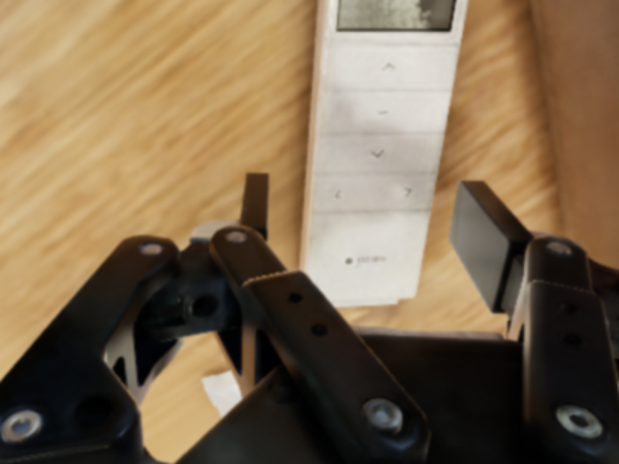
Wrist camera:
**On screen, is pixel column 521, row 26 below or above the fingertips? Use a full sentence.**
In the frame, pixel column 521, row 26 is above the fingertips.

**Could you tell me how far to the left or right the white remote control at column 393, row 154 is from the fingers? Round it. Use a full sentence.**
The lateral offset of the white remote control at column 393, row 154 from the gripper fingertips is 1 cm to the right.

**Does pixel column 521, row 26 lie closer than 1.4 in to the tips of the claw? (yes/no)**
no

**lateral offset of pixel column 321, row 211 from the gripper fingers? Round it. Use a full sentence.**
Compared with the fingertips, pixel column 321, row 211 sits off to the side by 1 cm to the left.

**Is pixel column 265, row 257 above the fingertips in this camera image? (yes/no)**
No.

